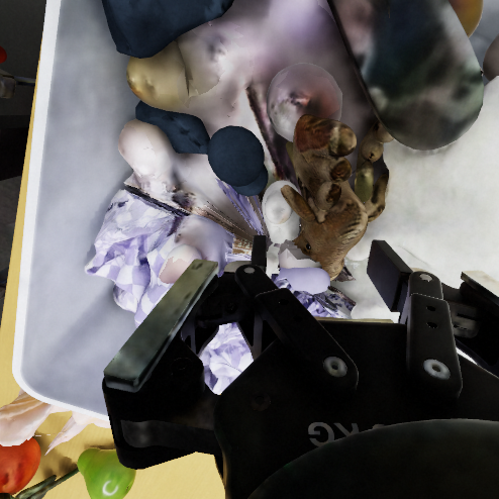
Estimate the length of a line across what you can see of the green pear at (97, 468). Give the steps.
Real span ≈ 9.7 cm
Edges: (81, 453), (125, 496)
Apparent span = √((125 − 81)² + (496 − 453)²) = 62 px
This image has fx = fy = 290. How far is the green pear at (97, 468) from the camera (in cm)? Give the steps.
Distance from the camera = focal length × real span ÷ apparent span = 290 × 9.7 ÷ 62 = 45.4 cm
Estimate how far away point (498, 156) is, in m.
0.161
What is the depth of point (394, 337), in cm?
9.2
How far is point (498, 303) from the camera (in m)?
0.107
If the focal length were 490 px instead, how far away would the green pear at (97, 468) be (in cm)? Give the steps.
Distance from the camera = focal length × real span ÷ apparent span = 490 × 9.7 ÷ 62 = 76.7 cm
